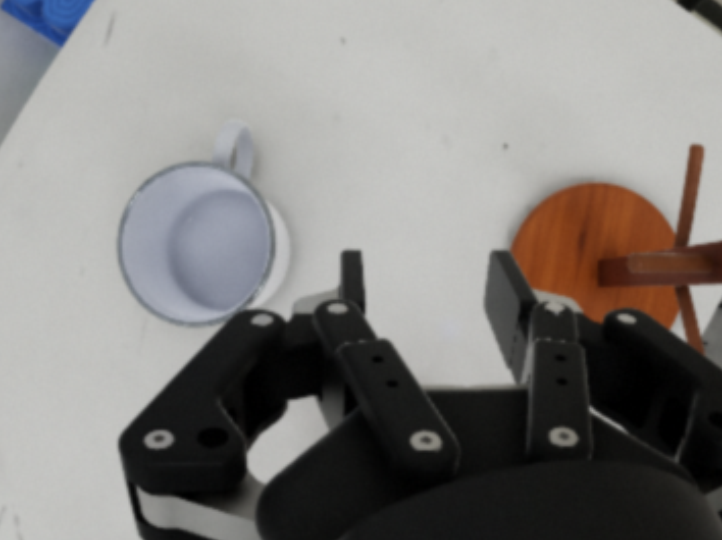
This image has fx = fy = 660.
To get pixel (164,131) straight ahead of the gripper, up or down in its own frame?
In the gripper's frame, pointing straight at pixel (164,131) requires the gripper to move down.

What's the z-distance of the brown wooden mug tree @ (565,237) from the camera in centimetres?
Its depth is about 48.1 centimeters.

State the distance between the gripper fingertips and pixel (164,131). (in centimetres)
About 37.4 centimeters straight-line.

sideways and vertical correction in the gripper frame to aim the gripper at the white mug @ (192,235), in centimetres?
Move the gripper 14.2 centimeters left and 10.5 centimeters down.

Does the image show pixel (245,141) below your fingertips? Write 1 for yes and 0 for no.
0.

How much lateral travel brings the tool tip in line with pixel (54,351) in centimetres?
26.9 centimeters left.

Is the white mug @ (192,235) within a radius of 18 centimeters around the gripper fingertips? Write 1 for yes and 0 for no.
0

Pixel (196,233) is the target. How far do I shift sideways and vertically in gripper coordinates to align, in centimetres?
Aligning the claw with pixel (196,233) in the gripper's own frame takes 13.9 centimeters left and 10.4 centimeters down.

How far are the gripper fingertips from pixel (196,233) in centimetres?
33.7 centimeters, roughly.

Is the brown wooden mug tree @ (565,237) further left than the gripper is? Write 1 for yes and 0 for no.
0

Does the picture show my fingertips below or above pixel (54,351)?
The fingertips appear above pixel (54,351) in the picture.

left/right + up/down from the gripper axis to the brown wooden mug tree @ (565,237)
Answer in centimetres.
To center the brown wooden mug tree @ (565,237) on the tool axis, the gripper moves 14.5 centimeters right and 9.3 centimeters down.

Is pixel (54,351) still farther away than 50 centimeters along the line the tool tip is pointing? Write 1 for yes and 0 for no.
0

